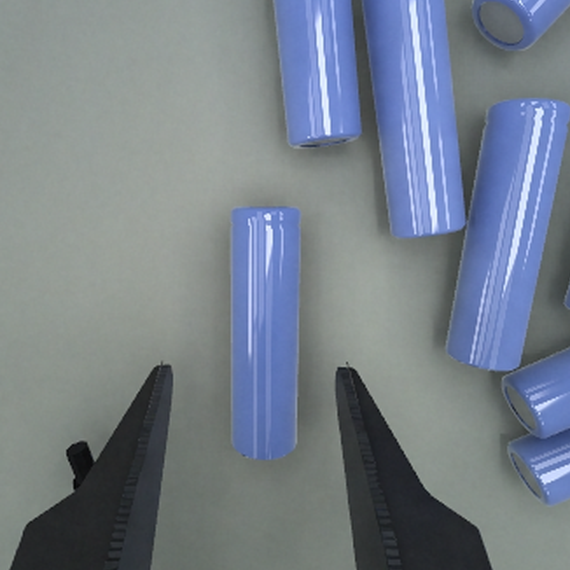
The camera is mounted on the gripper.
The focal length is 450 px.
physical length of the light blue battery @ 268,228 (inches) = 2.5
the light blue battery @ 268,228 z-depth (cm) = 10.7
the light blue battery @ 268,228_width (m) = 0.017
